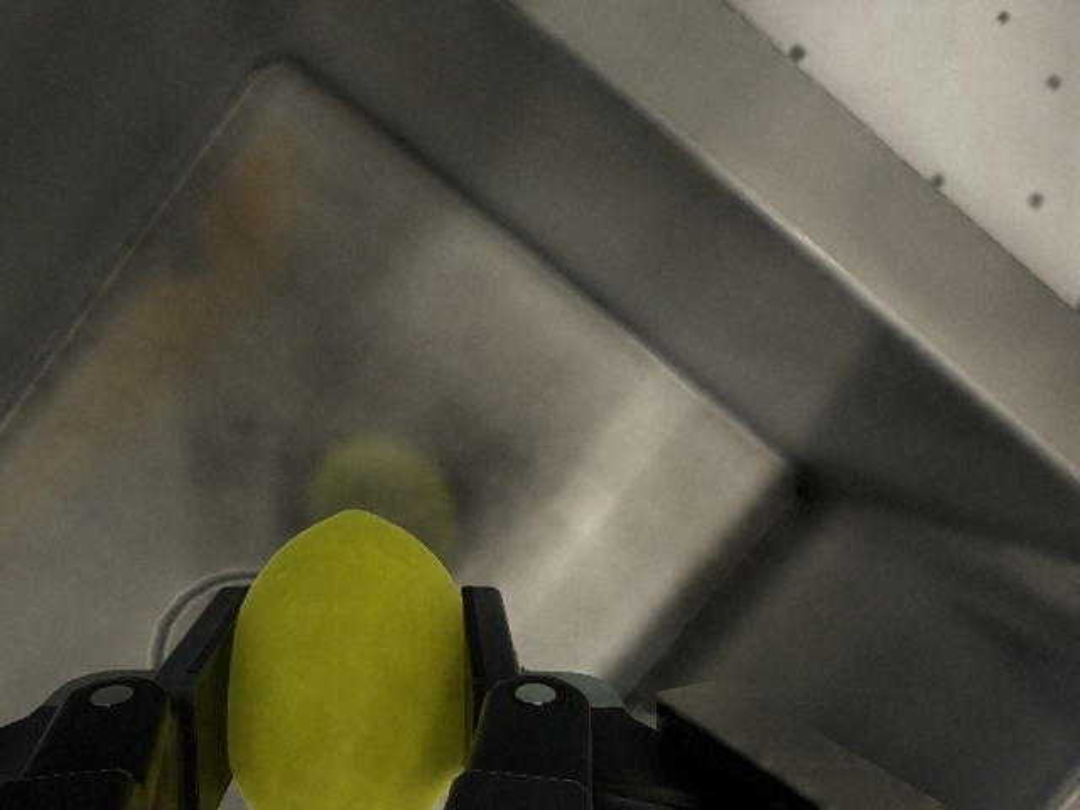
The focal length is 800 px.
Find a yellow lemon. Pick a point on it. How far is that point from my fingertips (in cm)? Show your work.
Where the fingertips would meet: at (362, 647), depth ≈ 13.5 cm
Yellow lemon: at (365, 637), depth ≈ 10.7 cm
Forward = object depth - fingertip depth = 10.7 - 13.5 = -2.8 cm
Right of the fingertips ≈ 0.3 cm
Down from the fingertips ≈ -1.0 cm
Distance = sqrt(forward^2 + right^2 + down^2) = sqrt((-2.8)^2 + 0.3^2 + (-1.0)^2) = 3.0 cm
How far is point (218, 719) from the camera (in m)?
0.108
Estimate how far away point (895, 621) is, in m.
0.129
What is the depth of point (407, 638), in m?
0.109
